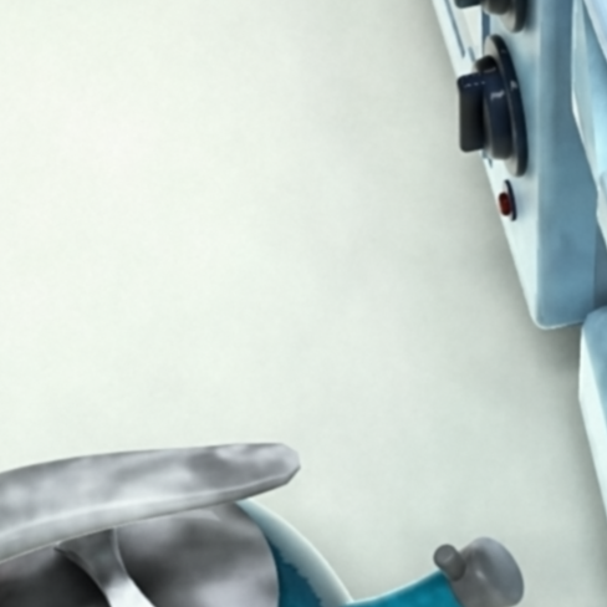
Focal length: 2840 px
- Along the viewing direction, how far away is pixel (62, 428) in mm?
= 790
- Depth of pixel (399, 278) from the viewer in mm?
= 816
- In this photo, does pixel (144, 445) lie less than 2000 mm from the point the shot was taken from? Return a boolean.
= True
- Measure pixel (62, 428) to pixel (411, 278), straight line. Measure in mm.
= 109
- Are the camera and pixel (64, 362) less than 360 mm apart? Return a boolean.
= False
